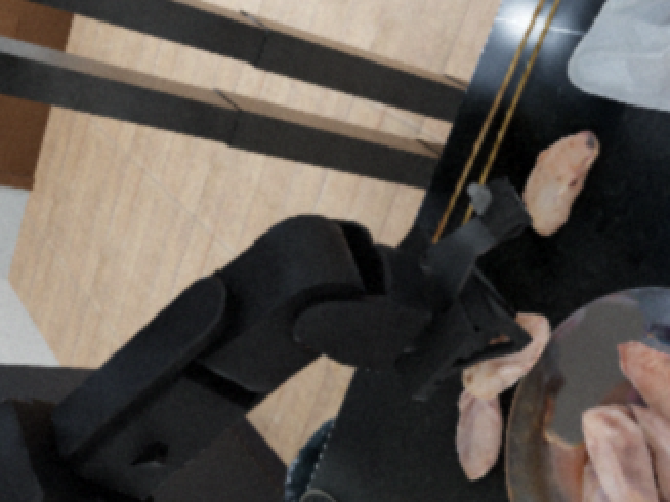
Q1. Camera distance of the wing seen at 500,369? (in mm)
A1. approximately 680 millimetres

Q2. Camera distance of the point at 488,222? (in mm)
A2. approximately 561 millimetres

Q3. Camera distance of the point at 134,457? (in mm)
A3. approximately 587 millimetres

